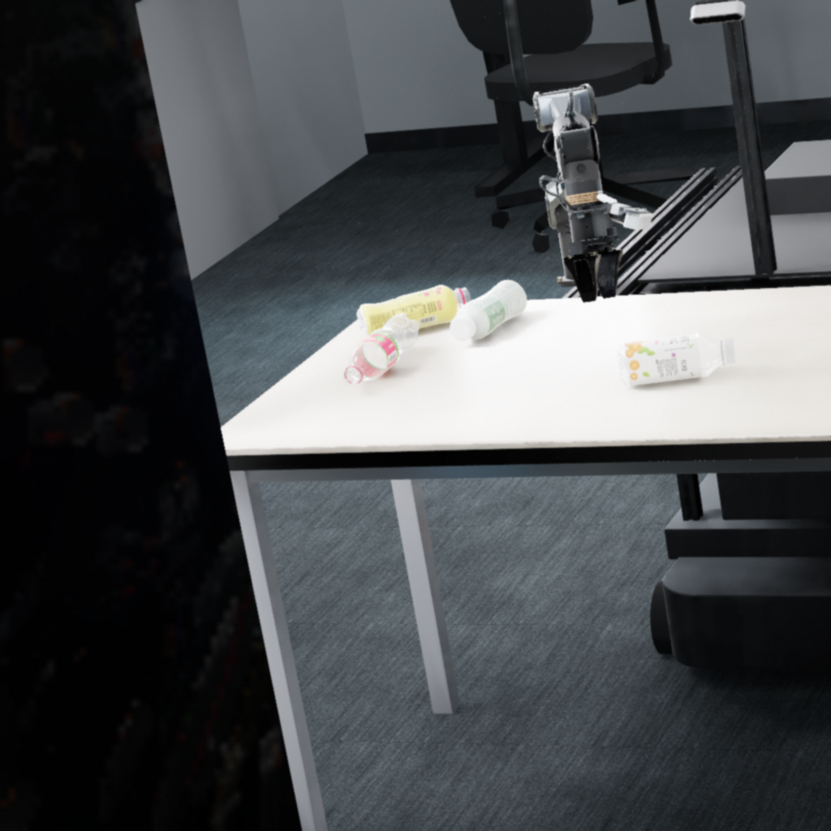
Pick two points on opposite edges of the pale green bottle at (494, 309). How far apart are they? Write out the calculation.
True size ≈ 5.7 cm
Endpoints: (484, 294), (502, 322)
Apparent size = √((502 - 484)² + (322 - 294)²) = 33 px
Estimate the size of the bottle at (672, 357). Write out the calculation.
True size ≈ 16.1 cm
Endpoints: (618, 365), (725, 351)
Apparent size = √((725 - 618)² + (365 - 351)²) = 108 px
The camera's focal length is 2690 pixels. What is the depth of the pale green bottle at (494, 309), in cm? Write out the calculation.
Depth = focal length · true size / apparent size = 2690 · 5.7 / 33 = 464.6 cm
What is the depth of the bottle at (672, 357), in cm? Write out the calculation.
Depth = focal length · true size / apparent size = 2690 · 16.1 / 108 = 401.0 cm
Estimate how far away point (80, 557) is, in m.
3.67
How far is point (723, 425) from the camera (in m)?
3.84
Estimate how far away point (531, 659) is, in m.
5.04
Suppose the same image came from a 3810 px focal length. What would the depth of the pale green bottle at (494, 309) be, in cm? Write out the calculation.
Depth = focal length · true size / apparent size = 3810 · 5.7 / 33 = 658.1 cm
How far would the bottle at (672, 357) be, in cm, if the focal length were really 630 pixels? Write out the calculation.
Depth = focal length · true size / apparent size = 630 · 16.1 / 108 = 93.9 cm
